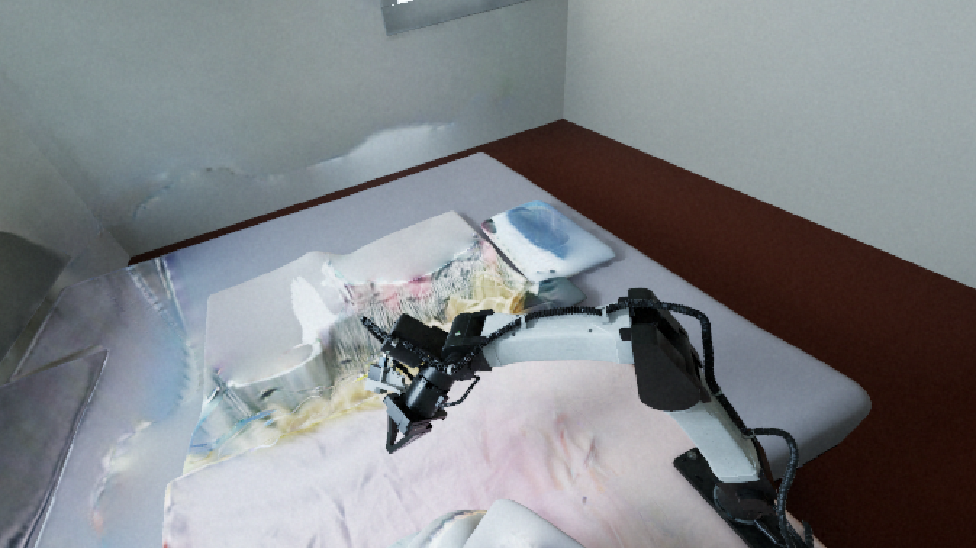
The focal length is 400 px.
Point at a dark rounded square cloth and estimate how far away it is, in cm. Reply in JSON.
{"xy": [563, 297], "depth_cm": 108.8}
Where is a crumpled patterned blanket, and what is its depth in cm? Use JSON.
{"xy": [244, 441], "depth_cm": 90.6}
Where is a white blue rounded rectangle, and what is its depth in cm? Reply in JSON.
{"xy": [543, 234], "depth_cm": 132.4}
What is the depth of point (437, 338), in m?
0.585
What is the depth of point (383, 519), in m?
0.734
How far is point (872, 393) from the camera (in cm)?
116.4
